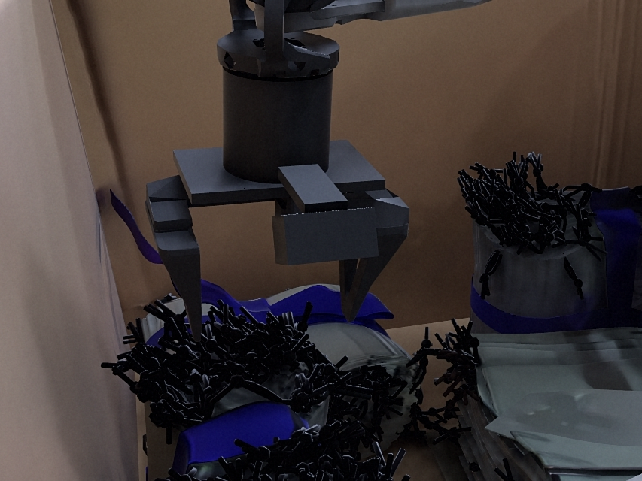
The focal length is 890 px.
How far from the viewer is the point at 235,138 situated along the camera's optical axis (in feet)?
1.491

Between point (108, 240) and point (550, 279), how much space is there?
1.437ft

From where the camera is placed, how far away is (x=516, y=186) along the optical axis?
0.870m

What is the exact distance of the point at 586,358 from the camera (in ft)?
2.476

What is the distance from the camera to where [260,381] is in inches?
23.28

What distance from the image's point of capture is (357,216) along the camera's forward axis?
1.305ft

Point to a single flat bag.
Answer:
(563, 414)

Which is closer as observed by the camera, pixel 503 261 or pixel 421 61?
pixel 503 261

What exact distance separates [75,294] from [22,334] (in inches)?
7.71

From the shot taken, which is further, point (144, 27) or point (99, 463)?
point (144, 27)

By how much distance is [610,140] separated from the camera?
995mm

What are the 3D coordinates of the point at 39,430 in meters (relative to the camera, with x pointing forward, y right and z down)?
(0.463, -0.147, 0.099)

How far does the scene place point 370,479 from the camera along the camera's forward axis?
0.496 metres

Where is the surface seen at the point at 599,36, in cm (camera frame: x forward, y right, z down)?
(94.2, 29.2, -21.5)

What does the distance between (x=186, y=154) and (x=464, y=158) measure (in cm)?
53.4

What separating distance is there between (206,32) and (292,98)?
451 mm

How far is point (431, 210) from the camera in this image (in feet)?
3.236

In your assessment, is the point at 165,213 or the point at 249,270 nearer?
the point at 165,213
